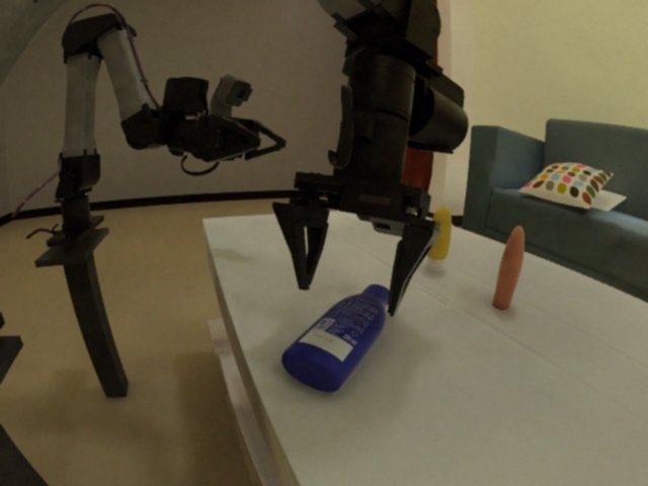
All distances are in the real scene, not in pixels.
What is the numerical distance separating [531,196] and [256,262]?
1.288 meters

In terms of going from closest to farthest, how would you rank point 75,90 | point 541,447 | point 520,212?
1. point 541,447
2. point 75,90
3. point 520,212

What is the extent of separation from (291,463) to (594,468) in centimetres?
20.6

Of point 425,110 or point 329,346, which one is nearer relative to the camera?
point 329,346

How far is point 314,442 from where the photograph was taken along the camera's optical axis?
0.168m

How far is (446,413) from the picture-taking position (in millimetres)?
190

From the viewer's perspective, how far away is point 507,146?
4.277 feet

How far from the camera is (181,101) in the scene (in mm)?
436

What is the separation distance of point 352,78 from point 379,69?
0.024 m

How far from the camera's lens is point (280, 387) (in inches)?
8.54

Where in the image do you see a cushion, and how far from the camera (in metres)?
[579, 187], 0.947 metres

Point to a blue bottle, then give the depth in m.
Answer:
[344,327], 0.245 m

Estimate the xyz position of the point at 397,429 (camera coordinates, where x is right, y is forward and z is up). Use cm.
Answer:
(4.9, 17.9, -12.4)

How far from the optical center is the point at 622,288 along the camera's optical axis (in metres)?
0.760

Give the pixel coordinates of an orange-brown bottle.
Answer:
[511, 276]

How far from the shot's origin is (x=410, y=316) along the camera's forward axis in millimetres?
328

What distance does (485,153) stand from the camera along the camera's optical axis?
134.5 centimetres

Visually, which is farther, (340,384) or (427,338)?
(427,338)

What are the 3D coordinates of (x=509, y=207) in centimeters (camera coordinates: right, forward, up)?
(84.7, 124.6, 16.4)

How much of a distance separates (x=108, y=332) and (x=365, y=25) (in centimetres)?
74.3
